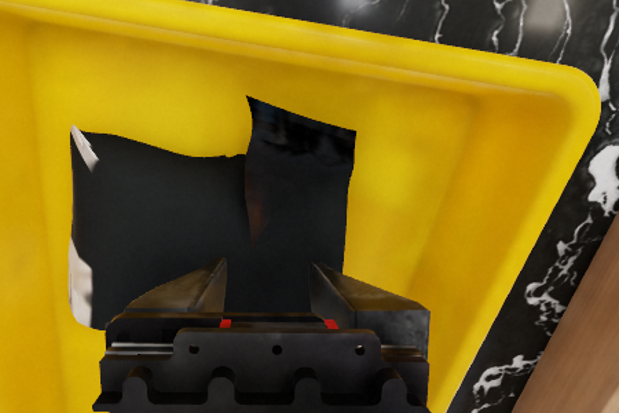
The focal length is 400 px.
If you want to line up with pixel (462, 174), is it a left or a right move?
right

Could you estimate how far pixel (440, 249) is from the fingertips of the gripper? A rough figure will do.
10 cm

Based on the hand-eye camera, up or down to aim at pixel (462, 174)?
up

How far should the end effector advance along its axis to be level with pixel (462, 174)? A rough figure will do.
2 cm

